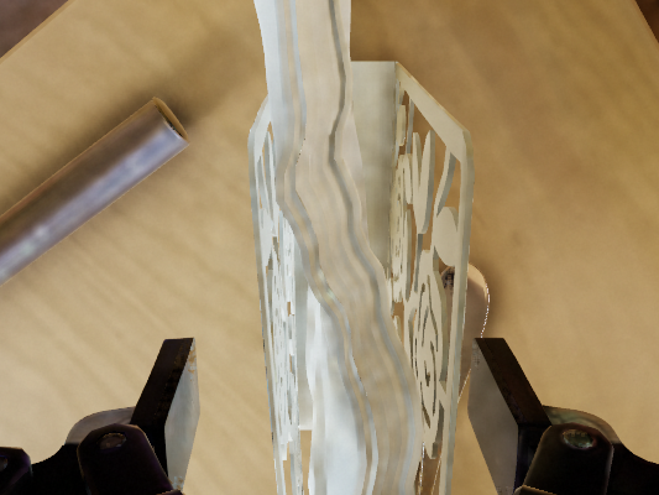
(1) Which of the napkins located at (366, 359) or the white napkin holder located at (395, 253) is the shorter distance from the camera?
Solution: The napkins is nearer.
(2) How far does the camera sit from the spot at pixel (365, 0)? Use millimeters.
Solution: 248 mm, roughly.
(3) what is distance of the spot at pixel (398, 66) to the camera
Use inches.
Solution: It's about 9.4 in away.
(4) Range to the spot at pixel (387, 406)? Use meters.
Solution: Roughly 0.114 m from the viewpoint.
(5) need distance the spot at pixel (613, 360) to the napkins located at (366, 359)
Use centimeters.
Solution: I'd say 22.1 cm.
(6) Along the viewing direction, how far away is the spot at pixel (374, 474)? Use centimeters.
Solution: About 11.6 cm.
